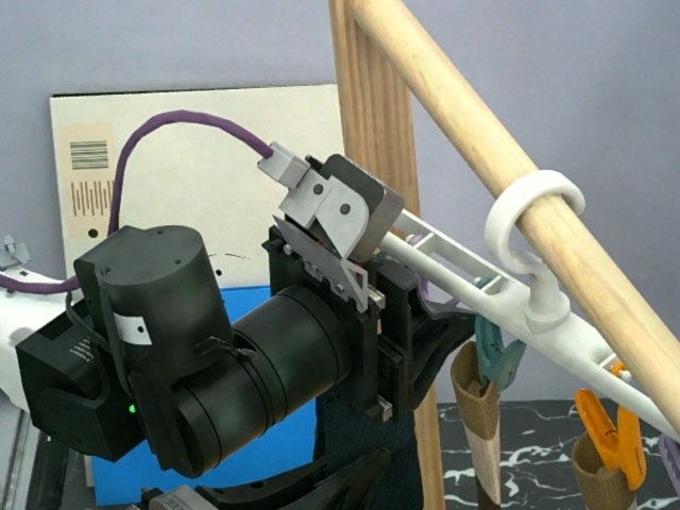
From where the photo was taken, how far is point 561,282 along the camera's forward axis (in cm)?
122.5

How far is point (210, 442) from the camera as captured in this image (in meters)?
1.274

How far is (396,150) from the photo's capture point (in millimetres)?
1493

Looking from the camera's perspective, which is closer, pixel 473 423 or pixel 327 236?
pixel 327 236

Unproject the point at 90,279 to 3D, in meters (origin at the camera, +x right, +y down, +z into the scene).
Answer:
(-0.127, 0.013, 1.276)

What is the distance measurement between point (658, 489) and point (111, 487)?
416mm

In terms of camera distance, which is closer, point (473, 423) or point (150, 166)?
point (473, 423)

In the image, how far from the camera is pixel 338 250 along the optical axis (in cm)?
125.6

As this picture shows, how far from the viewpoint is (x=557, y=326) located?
130.9cm

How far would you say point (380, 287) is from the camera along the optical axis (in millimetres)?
1308

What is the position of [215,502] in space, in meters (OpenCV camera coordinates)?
(-0.070, 0.138, 1.401)

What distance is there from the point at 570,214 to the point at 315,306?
0.503 feet

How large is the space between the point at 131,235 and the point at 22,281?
128mm

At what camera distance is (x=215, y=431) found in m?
1.274

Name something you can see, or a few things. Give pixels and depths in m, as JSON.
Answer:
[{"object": "white hanger", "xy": [567, 338], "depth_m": 1.305}]

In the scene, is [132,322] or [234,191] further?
[234,191]

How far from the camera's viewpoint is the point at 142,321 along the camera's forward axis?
124.5 centimetres

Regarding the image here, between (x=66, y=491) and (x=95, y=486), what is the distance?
0.033m
